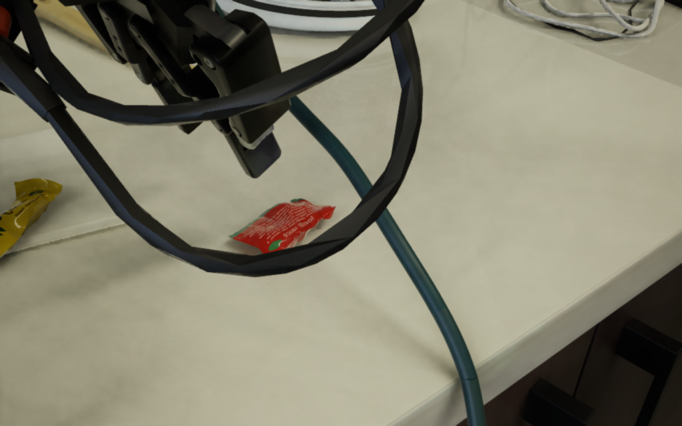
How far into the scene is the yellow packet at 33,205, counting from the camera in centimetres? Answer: 45.8 cm
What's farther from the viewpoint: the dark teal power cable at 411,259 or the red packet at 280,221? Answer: The red packet
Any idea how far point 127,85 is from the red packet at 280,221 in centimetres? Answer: 24.1 cm
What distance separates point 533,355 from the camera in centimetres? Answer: 44.1 cm
